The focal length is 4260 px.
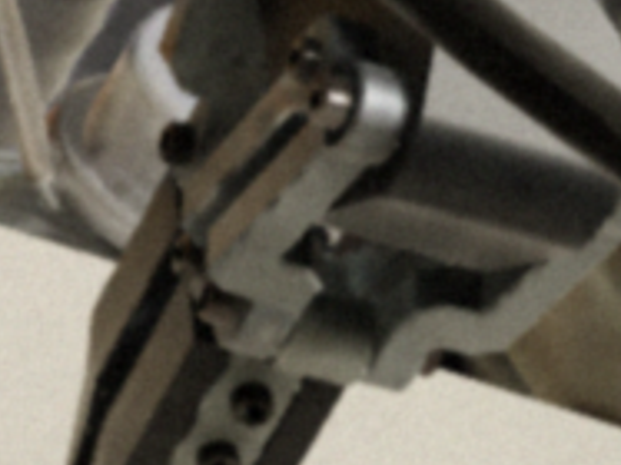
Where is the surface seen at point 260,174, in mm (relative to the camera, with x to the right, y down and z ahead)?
(-5, -6, 460)

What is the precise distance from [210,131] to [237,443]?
0.037 m

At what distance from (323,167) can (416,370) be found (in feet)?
0.144

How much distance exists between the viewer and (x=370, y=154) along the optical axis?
0.441 meters

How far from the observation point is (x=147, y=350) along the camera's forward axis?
0.508m

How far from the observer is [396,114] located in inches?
17.28

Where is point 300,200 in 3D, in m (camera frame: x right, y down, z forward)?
(-0.001, -0.003, 0.454)

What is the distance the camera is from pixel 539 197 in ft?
1.453

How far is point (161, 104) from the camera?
2.357ft

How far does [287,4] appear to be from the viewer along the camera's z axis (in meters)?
0.486

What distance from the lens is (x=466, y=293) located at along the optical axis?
0.475 metres

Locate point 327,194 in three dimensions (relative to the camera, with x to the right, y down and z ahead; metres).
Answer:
(0.002, -0.004, 0.452)

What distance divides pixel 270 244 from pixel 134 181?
10.36 inches

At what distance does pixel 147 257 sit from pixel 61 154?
217 millimetres

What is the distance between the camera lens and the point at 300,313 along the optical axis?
47.9 cm

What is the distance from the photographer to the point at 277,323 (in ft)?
1.564
